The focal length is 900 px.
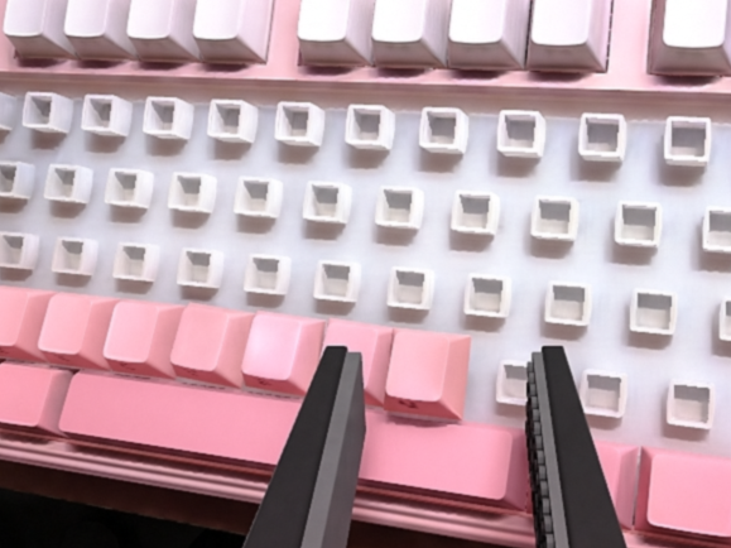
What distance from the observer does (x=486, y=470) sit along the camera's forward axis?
7.57 inches

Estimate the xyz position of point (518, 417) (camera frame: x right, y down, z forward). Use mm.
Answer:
(35, 33, 205)

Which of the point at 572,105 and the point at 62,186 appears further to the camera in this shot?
the point at 62,186

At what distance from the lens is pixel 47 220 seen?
25.7 cm

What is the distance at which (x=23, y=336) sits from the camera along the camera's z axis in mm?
239

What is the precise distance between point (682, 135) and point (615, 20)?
0.030 m

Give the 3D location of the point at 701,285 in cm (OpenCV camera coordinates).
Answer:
(7.4, 0.3, 19.2)

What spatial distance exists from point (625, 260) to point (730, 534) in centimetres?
6.2

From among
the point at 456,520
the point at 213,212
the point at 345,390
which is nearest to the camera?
the point at 345,390

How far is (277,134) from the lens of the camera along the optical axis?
224 millimetres

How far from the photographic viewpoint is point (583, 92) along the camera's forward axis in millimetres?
199

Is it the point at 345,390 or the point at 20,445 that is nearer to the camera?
the point at 345,390

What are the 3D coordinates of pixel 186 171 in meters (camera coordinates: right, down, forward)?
(-0.047, -0.027, 0.242)

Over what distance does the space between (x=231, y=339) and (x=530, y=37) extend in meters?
0.099

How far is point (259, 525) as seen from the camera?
141 millimetres

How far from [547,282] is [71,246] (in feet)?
0.428

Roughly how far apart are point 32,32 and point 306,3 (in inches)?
3.06

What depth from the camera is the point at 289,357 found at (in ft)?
0.691

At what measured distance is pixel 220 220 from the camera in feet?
0.777

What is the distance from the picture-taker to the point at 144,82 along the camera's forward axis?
0.248m

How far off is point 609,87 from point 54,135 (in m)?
0.153

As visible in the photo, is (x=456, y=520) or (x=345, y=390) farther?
(x=456, y=520)

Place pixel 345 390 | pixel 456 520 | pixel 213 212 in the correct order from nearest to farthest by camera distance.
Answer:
pixel 345 390 < pixel 456 520 < pixel 213 212
